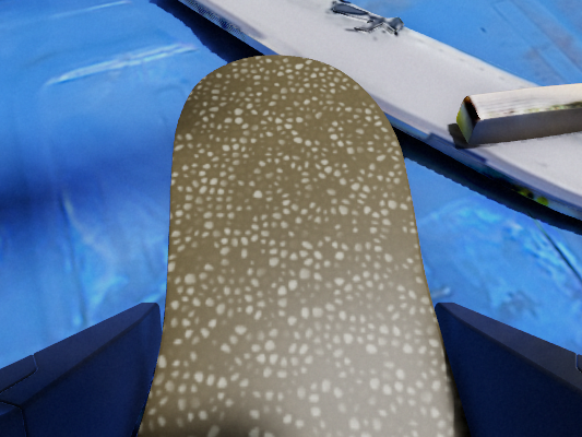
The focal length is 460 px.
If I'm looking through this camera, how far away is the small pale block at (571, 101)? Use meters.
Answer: about 0.148m
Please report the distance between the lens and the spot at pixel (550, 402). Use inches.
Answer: about 2.8in
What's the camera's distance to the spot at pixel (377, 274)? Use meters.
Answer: about 0.110m
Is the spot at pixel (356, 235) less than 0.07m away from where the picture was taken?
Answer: no
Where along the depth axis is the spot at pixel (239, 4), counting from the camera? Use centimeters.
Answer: about 17.9cm
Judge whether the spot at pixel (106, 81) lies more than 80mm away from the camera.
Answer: yes
